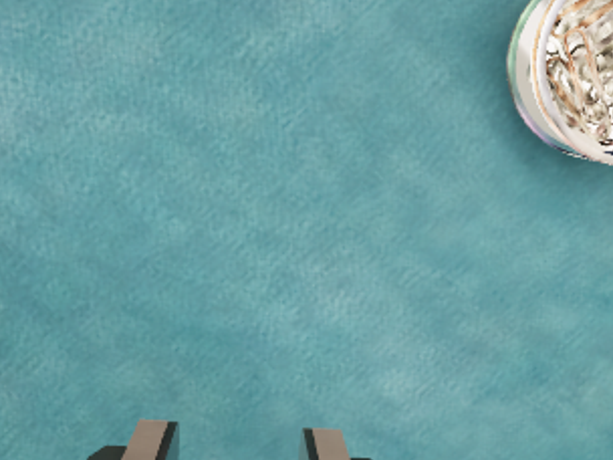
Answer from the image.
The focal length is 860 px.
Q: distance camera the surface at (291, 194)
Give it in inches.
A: approximately 10.9 in
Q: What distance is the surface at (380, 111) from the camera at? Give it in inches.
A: approximately 10.7 in
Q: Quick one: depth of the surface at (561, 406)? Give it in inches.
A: approximately 11.4 in
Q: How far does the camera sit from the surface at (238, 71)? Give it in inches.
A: approximately 10.6 in
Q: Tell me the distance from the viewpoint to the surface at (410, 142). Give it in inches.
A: approximately 10.8 in
